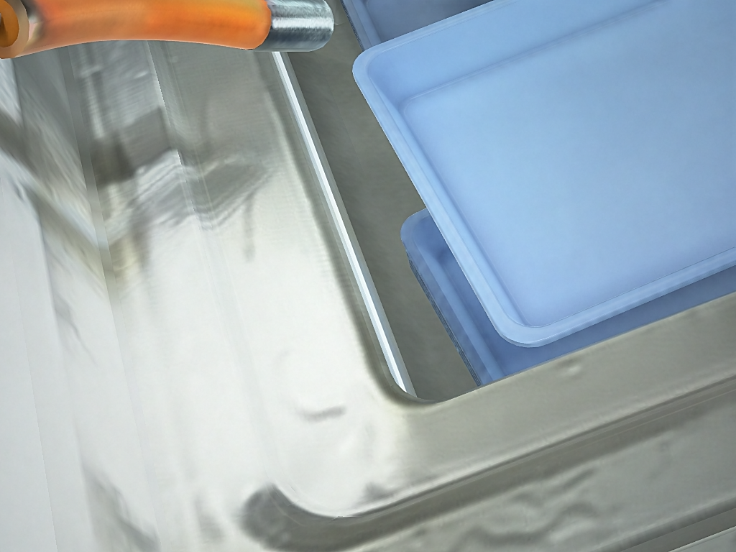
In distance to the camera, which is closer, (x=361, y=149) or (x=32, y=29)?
(x=32, y=29)

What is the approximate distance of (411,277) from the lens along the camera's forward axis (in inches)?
27.49

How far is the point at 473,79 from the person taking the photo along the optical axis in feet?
1.746

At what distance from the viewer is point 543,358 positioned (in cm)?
61.0

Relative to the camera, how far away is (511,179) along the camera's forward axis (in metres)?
0.489

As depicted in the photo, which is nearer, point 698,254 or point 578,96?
point 698,254

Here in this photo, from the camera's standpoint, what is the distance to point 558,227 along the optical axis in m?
0.467

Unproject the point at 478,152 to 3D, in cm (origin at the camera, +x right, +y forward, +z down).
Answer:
(5.6, 50.2, -6.3)

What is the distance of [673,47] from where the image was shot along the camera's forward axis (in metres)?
0.523

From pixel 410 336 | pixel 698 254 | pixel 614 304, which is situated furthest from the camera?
pixel 410 336

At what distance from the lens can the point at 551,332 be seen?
0.402m

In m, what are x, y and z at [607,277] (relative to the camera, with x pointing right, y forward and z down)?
(0.109, 0.447, 0.001)

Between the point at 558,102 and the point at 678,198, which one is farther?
the point at 558,102

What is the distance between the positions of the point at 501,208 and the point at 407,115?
8.2 cm

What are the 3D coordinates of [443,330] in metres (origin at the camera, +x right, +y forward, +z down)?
(0.052, 0.673, 0.037)

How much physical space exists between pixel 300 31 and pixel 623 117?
0.206m

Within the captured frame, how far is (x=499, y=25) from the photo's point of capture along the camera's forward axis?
525 millimetres

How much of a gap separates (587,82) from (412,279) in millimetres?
224

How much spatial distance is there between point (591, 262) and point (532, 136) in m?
0.084

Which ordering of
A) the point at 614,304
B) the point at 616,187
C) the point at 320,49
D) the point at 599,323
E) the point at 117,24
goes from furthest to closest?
1. the point at 320,49
2. the point at 599,323
3. the point at 616,187
4. the point at 614,304
5. the point at 117,24

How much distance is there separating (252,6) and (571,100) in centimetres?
22.6

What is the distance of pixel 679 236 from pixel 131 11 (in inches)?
10.86

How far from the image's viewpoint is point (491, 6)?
520 mm
